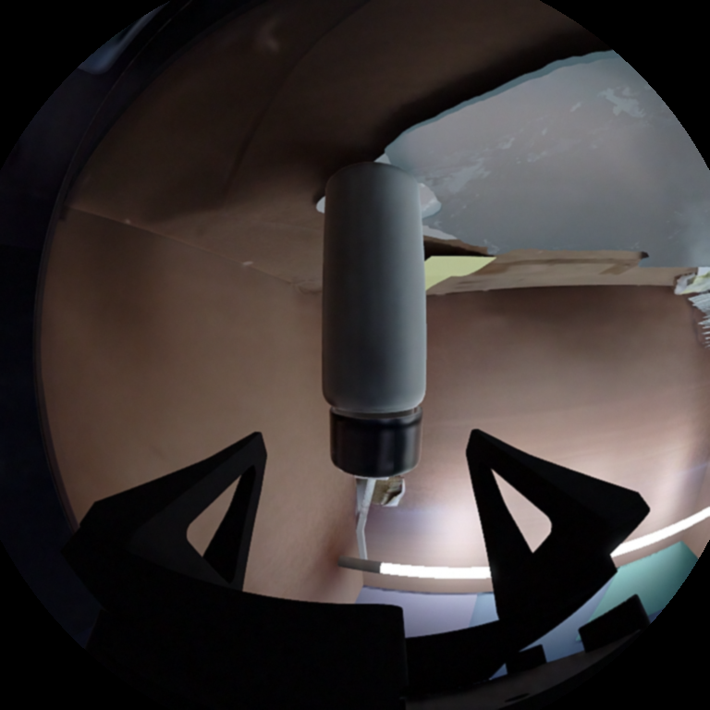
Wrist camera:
Operator: Estimate the distance between the camera and the bottle @ [385, 319]. Reply in plain English.
Robot: 13.9 centimetres from the camera.
Operator: Any idea how far the bottle @ [385, 319] is from the point at [484, 479]? Reply in plain English.
Robot: Straight line: 8.9 centimetres.
Operator: The point at [572, 134] — depth? Reply in plain English.
Robot: Approximately 8.1 centimetres.
Operator: farther from camera: the point at [304, 456] or the point at [110, 264]? Reply in plain English.
Robot: The point at [304, 456], I'd say.
Operator: Which has the larger depth value, the point at [441, 600] or the point at [301, 419]? Reply in plain English.
Robot: Probably the point at [441, 600].
Operator: nearer the camera? the point at [263, 603] or the point at [484, 479]
Reply in plain English.
Robot: Closer: the point at [263, 603]
Operator: Say how far the point at [301, 419] is from the point at [263, 603]. Reply in plain English.
Robot: My estimate is 42.5 centimetres.
